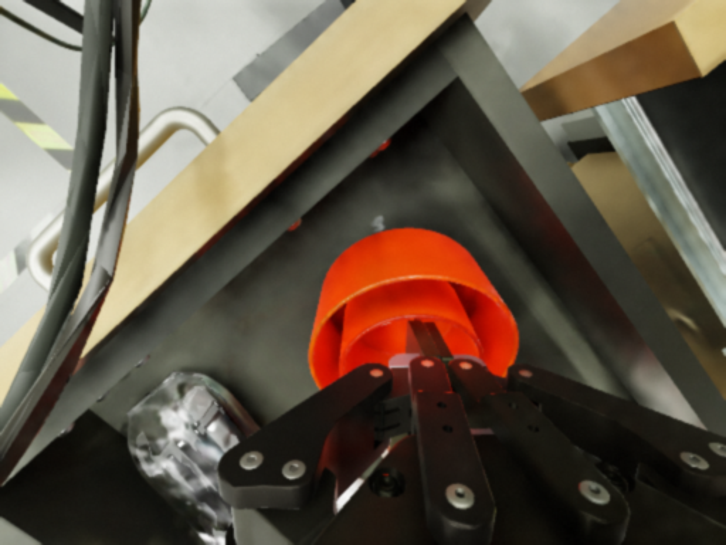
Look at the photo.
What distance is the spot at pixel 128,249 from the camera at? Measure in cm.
10.9 cm
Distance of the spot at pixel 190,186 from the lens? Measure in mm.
105 mm
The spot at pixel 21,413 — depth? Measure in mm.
65 mm
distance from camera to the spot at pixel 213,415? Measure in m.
0.196 m
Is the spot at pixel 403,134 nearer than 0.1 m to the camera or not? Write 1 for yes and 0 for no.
0
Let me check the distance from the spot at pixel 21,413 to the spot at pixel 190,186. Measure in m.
0.065 m
